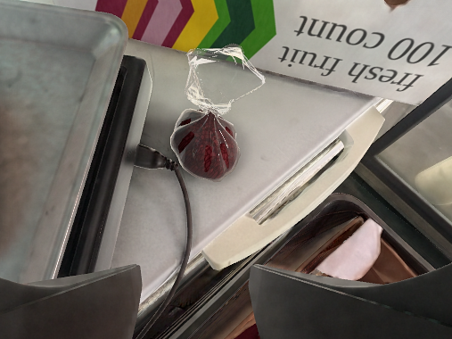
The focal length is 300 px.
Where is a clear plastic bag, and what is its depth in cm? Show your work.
Location: (214, 144)
Endpoints: (204, 179), (230, 43)
Size in the image = √((230 − 204)² + (179 − 43)²) = 138 px
Actual size ≈ 12.6 cm
Depth = focal length × actual size / size in the image = 300 × 12.6 / 138 = 27.4 cm
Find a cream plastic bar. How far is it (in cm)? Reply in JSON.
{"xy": [218, 255], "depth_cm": 31.1}
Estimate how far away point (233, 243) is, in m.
0.317
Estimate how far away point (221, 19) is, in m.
0.337
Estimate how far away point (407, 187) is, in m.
1.161
